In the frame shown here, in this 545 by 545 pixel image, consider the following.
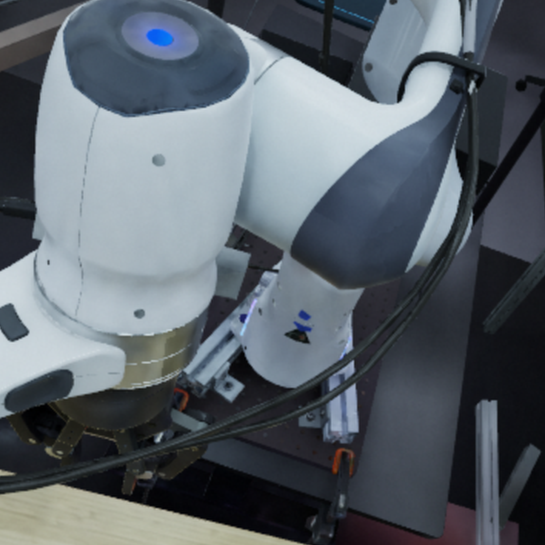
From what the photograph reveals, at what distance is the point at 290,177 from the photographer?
1.078ft

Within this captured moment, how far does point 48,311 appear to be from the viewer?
33.2cm

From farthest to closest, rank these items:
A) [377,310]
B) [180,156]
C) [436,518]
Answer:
[377,310] > [436,518] > [180,156]

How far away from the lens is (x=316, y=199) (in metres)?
0.33

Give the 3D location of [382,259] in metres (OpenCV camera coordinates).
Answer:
(0.058, -0.006, 0.331)

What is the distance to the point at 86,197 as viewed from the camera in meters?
0.27

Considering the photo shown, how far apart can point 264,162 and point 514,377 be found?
190.4 cm

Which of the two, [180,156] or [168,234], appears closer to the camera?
[180,156]

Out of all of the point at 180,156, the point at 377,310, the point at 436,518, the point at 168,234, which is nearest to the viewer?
the point at 180,156

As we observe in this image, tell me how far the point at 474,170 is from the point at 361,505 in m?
0.68

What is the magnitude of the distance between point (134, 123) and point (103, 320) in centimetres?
10.6

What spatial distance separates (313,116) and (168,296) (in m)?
0.11

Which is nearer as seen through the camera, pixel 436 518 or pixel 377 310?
pixel 436 518

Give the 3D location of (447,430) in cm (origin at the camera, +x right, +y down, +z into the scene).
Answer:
(28.7, 26.0, 100.5)

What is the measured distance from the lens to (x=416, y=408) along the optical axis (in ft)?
3.34

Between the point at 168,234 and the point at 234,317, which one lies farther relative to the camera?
the point at 234,317

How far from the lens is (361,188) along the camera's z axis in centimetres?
31.7

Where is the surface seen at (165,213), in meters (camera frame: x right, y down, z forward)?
(-0.041, -0.023, 0.274)

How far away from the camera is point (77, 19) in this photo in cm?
26.8

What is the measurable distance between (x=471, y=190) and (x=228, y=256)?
176 millimetres

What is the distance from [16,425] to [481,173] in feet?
3.70

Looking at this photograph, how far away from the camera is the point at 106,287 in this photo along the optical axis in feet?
1.01

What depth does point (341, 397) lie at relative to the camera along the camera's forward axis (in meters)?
0.95
